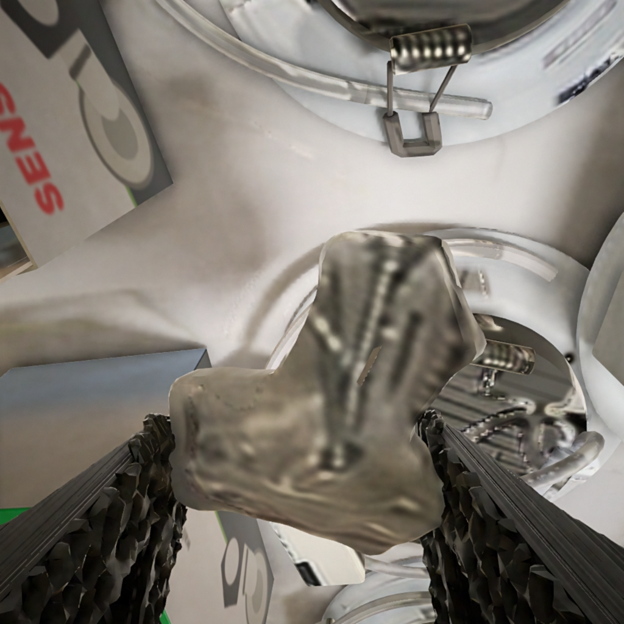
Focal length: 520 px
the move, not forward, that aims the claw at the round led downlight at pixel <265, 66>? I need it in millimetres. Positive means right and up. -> [-9, 58]
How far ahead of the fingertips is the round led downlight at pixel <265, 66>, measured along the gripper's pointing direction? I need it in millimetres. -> 69
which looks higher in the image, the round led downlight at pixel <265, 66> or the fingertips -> the round led downlight at pixel <265, 66>
